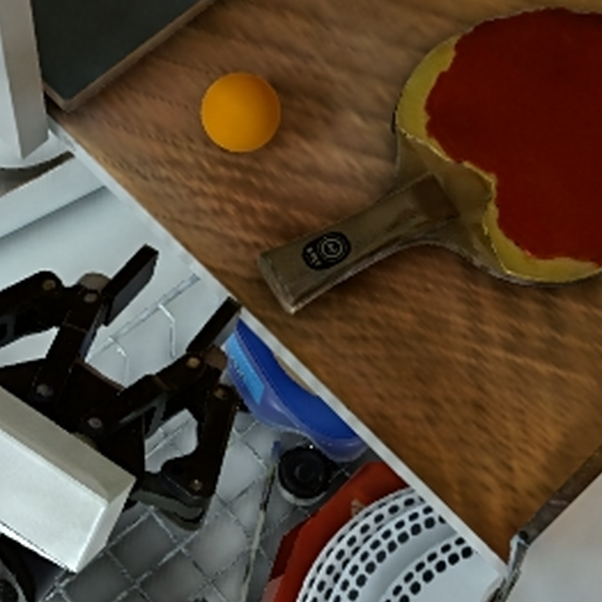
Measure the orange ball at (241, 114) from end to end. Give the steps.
Real size ≈ 3.9 cm
Edges: (241, 73), (241, 151)
Apparent size = 151 − 73 = 78 px
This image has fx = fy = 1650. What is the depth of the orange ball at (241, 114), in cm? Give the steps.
Depth = focal length × real size ÷ apparent size = 1650 × 3.9 ÷ 78 = 82.5 cm
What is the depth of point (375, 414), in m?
0.798
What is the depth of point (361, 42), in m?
0.878
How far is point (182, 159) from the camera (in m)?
0.842
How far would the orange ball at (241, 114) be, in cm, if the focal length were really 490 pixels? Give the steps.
Depth = focal length × real size ÷ apparent size = 490 × 3.9 ÷ 78 = 24.5 cm
